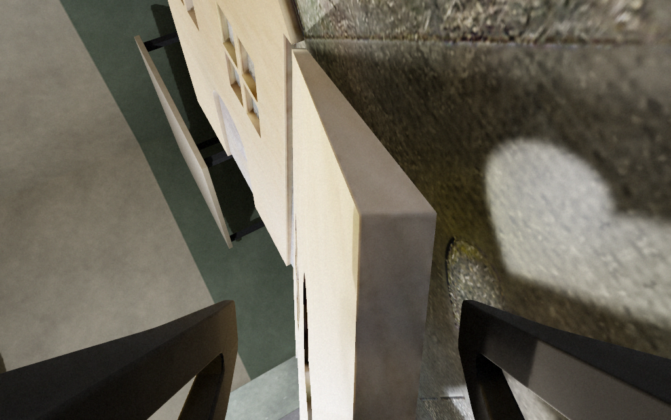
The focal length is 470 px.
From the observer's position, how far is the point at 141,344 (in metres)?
0.07

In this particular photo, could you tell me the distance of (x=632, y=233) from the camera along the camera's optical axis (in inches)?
9.10

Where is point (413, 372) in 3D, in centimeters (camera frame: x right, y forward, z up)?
(1.7, 10.1, -3.5)

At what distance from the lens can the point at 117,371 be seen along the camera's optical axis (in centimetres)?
6.1

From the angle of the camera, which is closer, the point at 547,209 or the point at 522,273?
the point at 547,209

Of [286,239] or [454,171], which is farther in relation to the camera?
[286,239]

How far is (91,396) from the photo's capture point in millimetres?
54

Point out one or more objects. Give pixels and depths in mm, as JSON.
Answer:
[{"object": "house shaped plywood panel", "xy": [338, 327], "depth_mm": 128}]

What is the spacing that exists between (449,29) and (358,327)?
24.4 cm

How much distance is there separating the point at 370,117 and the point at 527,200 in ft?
0.63

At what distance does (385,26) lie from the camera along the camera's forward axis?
35.2 centimetres

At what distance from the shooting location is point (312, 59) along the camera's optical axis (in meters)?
0.38

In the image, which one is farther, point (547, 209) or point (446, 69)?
point (446, 69)

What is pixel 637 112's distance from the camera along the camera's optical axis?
0.20 m

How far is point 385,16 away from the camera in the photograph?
34.6 centimetres

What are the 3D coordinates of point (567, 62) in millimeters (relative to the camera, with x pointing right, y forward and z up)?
(109, 222, 69)

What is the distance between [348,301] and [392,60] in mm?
296

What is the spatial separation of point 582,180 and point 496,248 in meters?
0.11
